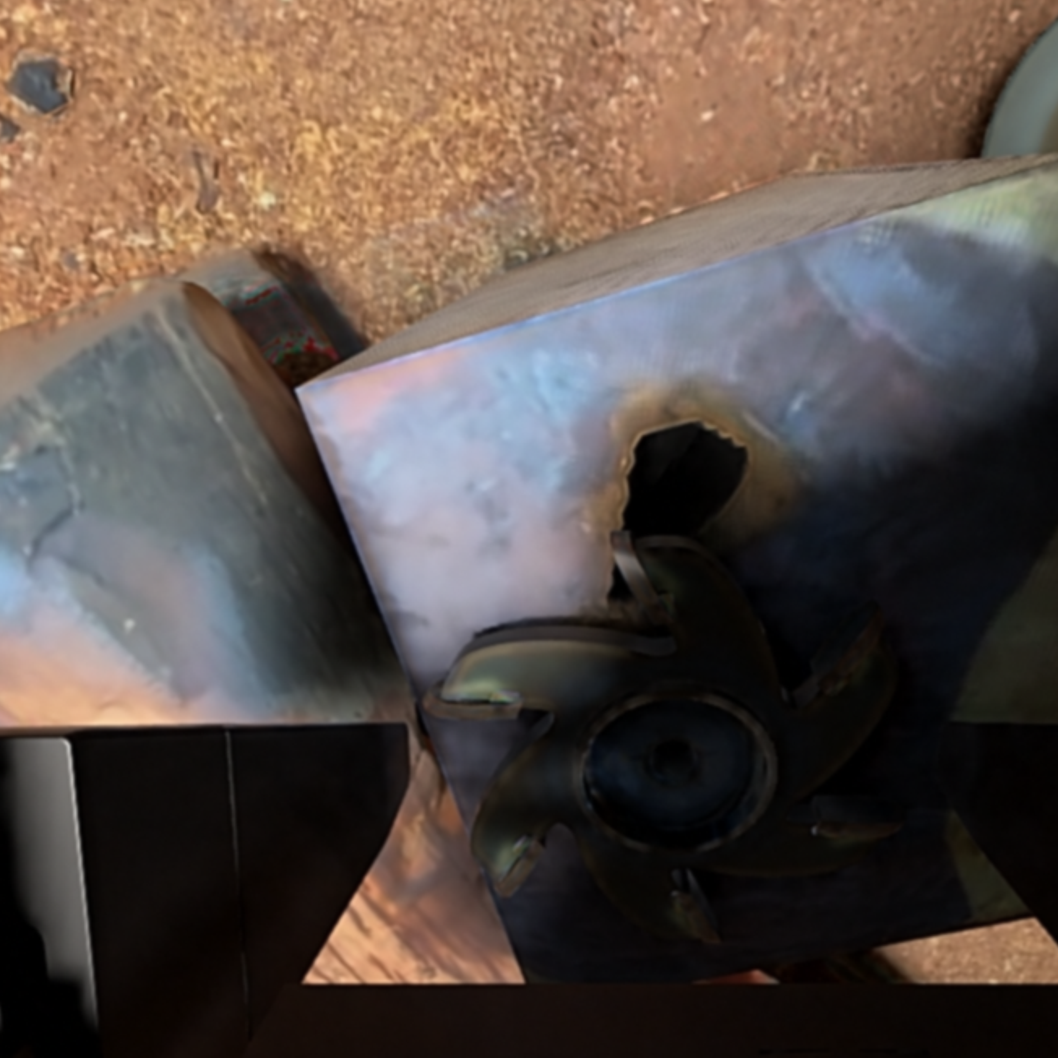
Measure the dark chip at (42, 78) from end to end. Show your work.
Real span ≈ 2.1 cm
Endpoints: (30, 116), (49, 58)
Apparent span = sqrt((49 - 30)^2 + (116 - 58)^2) = 61 px
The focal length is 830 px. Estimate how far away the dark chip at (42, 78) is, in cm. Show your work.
Depth = focal length * real span / apparent span = 830 * 2.1 / 61 = 28.6 cm
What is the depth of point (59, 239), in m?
0.29
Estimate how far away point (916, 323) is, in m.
0.11
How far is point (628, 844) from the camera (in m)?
0.14
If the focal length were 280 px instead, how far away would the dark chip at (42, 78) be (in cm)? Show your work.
Depth = focal length * real span / apparent span = 280 * 2.1 / 61 = 9.6 cm
